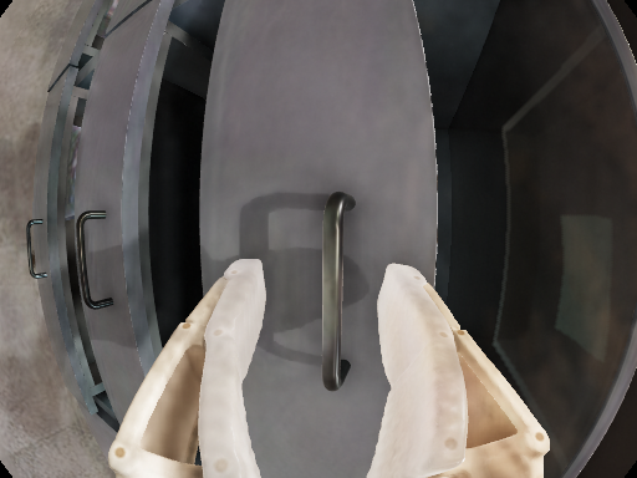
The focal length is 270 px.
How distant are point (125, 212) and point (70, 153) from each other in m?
0.298

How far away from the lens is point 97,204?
0.205 meters

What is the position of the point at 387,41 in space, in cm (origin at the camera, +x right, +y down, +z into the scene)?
(3.7, -10.6, 11.3)

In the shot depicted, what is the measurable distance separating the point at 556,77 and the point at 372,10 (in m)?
0.149

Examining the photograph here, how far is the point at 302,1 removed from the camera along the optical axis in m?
0.125

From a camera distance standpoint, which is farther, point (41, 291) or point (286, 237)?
point (41, 291)

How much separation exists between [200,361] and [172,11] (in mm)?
348

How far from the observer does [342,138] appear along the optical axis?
125mm

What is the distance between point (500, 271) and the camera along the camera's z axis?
27.8cm

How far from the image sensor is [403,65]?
112 millimetres

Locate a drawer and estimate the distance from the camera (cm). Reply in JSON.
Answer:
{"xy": [123, 9], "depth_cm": 19.4}

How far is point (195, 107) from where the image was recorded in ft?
1.227

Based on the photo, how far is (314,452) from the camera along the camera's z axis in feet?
0.474

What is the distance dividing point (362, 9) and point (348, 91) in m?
0.060

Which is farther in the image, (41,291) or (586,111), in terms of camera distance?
(41,291)

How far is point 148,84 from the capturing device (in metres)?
0.194

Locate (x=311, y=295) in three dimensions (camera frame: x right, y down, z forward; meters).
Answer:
(-0.004, 0.029, 0.136)

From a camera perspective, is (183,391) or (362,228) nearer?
(183,391)
